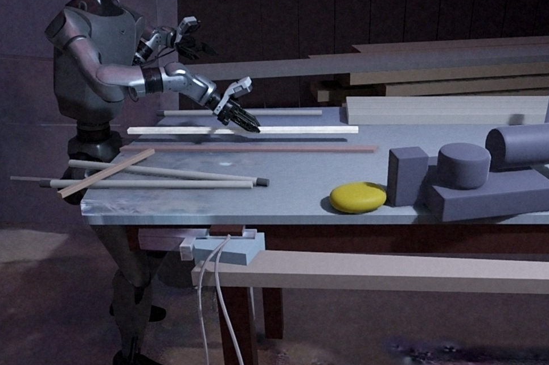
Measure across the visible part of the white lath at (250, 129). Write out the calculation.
Actual size: about 55.9 cm
Opposite edges: (127, 130), (358, 129)
Size in pixels = sqrt((358 - 127)^2 + (130 - 129)^2) = 231 px
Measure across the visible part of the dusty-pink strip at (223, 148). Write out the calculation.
Actual size: about 61.4 cm
Opposite edges: (119, 148), (378, 148)
Size in pixels = 378 - 119 = 259 px
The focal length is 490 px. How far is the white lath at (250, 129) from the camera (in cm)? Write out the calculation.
Depth = focal length * actual size / size in pixels = 490 * 55.9 / 231 = 118.6 cm
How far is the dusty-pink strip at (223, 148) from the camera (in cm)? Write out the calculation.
Depth = focal length * actual size / size in pixels = 490 * 61.4 / 259 = 116.2 cm
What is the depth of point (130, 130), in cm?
120.3
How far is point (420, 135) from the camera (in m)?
1.255
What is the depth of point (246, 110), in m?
1.469
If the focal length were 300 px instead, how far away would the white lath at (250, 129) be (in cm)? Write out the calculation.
Depth = focal length * actual size / size in pixels = 300 * 55.9 / 231 = 72.6 cm
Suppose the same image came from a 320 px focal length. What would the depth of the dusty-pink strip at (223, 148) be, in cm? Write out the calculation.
Depth = focal length * actual size / size in pixels = 320 * 61.4 / 259 = 75.9 cm
